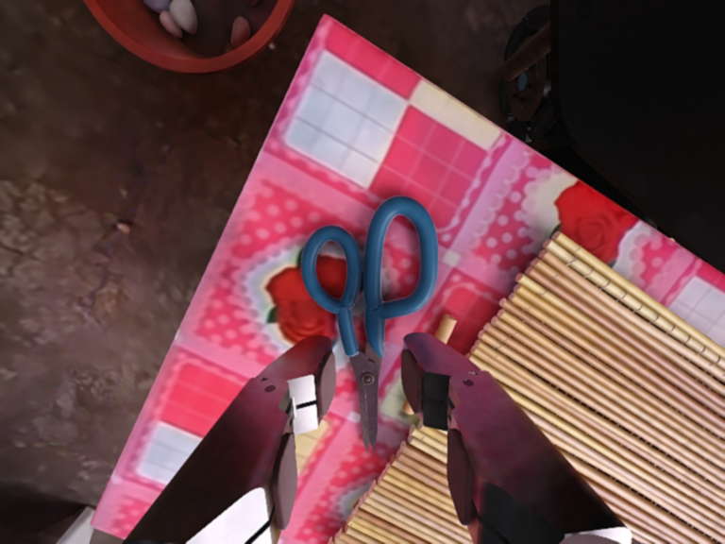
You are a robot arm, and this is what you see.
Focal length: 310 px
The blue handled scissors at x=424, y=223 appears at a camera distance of 196 millimeters.
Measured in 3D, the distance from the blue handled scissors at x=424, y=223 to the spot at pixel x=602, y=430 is 214 millimeters.
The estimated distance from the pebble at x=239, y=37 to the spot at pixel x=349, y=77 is 355 millimeters.
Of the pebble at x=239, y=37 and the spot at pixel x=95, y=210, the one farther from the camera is the spot at pixel x=95, y=210.
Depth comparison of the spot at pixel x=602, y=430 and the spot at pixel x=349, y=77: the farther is the spot at pixel x=602, y=430.
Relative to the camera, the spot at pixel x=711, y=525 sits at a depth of 257 millimeters.
